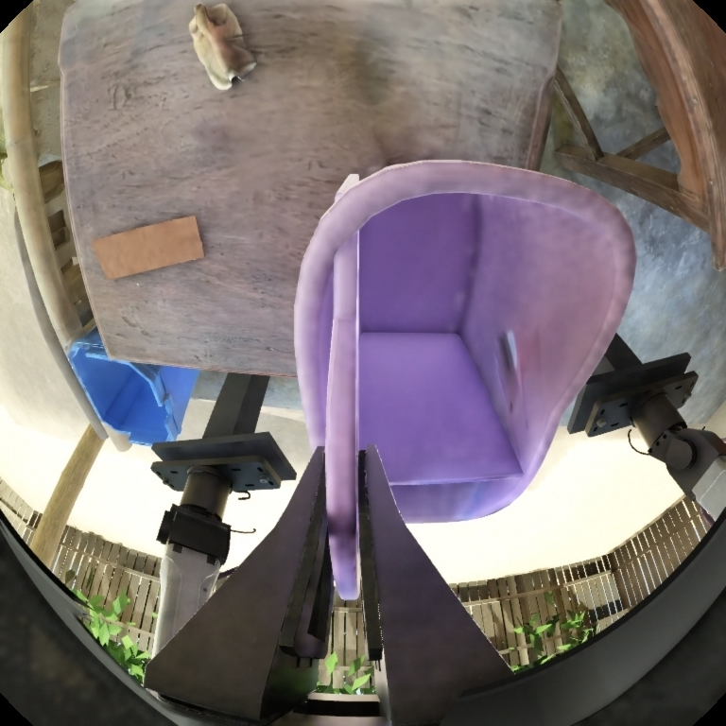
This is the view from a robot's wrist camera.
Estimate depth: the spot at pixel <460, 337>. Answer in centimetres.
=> 28.7 cm or so.
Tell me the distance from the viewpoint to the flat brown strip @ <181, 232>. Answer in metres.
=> That's 0.242 m.
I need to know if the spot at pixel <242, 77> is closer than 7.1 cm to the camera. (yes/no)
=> no
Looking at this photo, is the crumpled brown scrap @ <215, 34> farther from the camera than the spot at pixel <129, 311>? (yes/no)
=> no
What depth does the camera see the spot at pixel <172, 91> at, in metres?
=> The camera is 0.168 m from the spot at pixel <172, 91>.
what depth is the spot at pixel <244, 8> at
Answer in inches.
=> Looks like 5.2 in.
